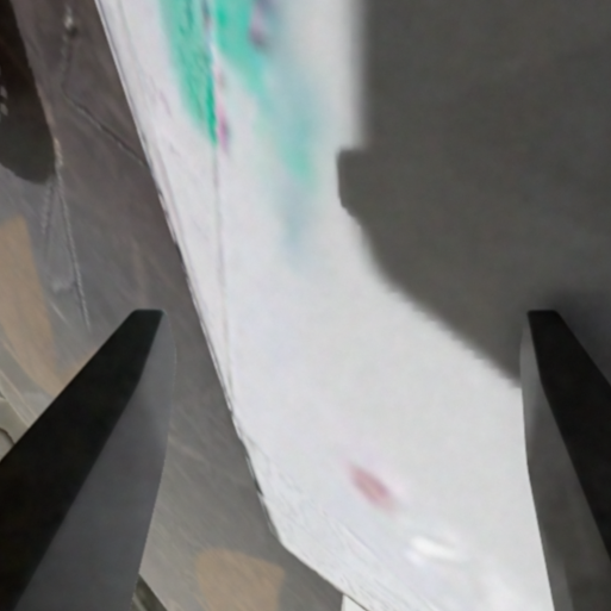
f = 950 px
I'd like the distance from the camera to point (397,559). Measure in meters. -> Roughly 0.208 m from the viewpoint.
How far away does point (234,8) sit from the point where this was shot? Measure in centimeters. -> 13.8 cm from the camera.
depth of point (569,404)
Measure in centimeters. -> Looks like 10.7 cm.
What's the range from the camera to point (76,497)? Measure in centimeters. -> It's about 10.2 cm away.
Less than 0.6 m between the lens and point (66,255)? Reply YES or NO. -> YES
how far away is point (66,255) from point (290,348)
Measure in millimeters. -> I'd say 107 mm.
